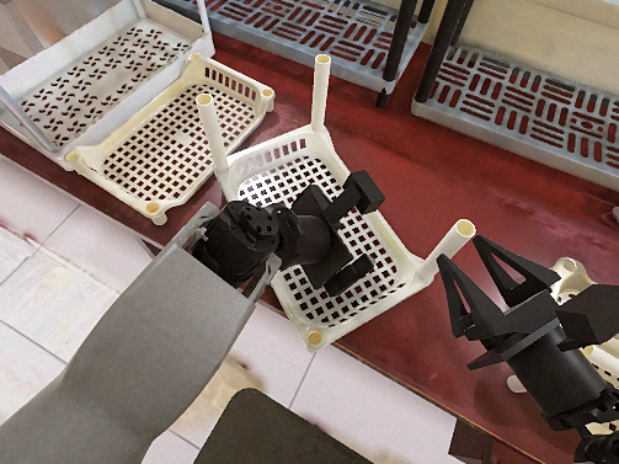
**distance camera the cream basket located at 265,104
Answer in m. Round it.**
0.62 m

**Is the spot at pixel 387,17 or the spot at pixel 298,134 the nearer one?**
the spot at pixel 298,134

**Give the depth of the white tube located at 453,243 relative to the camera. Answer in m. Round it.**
0.38 m

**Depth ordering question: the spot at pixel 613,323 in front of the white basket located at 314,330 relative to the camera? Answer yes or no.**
yes

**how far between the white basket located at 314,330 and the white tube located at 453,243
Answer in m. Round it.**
0.19 m

